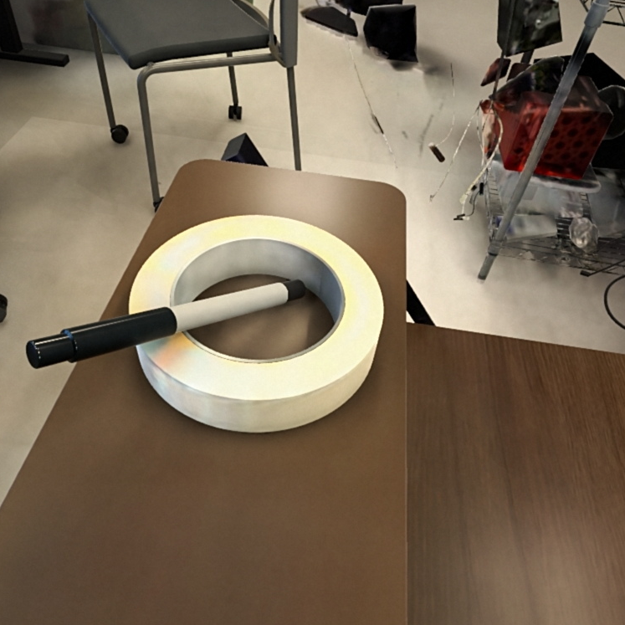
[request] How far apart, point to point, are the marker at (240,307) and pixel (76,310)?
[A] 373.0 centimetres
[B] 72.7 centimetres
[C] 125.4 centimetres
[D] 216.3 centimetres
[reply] [C]
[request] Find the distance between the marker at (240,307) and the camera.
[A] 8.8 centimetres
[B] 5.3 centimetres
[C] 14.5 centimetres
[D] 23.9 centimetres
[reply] [D]
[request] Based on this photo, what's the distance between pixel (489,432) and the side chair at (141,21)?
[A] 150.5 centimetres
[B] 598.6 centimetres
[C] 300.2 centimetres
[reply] [A]
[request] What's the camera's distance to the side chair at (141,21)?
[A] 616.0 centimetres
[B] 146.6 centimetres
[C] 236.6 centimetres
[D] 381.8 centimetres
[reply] [B]
